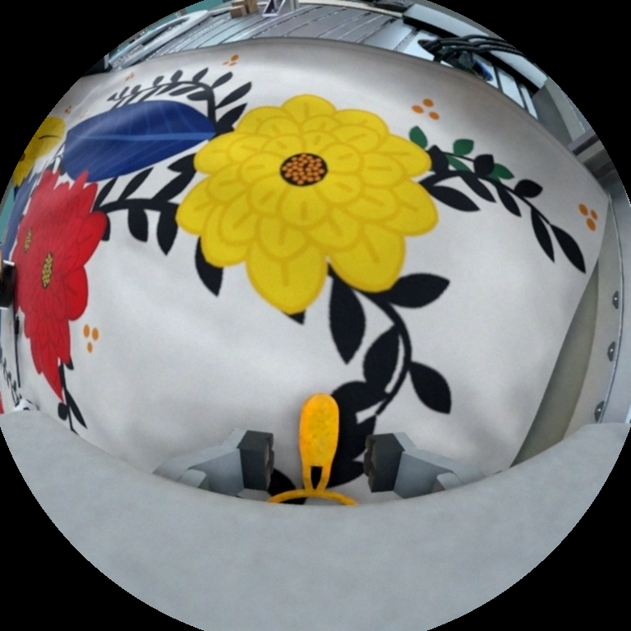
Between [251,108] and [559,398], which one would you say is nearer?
[559,398]

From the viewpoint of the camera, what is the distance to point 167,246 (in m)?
0.10

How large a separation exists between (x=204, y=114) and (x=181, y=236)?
9.9cm

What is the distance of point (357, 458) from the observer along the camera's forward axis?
95 millimetres

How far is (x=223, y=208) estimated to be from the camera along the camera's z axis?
99 mm

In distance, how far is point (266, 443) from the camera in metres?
0.07

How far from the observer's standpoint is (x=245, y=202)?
0.10m

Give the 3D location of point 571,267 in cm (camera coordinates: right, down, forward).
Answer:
(16.0, -3.0, 7.7)

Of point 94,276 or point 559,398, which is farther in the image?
point 94,276

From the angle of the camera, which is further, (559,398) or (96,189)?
(96,189)

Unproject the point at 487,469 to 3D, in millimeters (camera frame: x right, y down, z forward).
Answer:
(103, 92, 88)

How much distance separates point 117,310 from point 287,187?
11.6 cm

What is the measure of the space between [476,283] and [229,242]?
12.2 centimetres

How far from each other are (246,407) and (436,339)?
91 mm

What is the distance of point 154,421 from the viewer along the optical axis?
9.7 cm

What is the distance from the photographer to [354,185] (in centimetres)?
9.5

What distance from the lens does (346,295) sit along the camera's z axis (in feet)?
0.32
